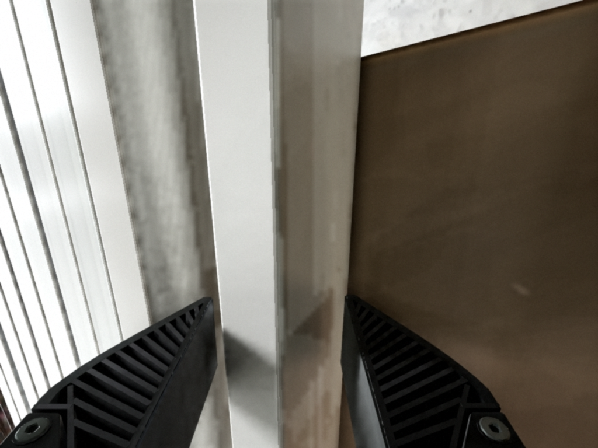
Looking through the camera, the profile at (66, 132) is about 10.6 cm away.
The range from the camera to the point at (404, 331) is 8.9 cm.
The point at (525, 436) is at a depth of 10.6 cm.
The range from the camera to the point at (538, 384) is 10.0 cm.
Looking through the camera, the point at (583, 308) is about 8.9 cm away.
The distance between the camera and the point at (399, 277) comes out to 11.3 cm.
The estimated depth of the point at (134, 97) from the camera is 9.6 cm.
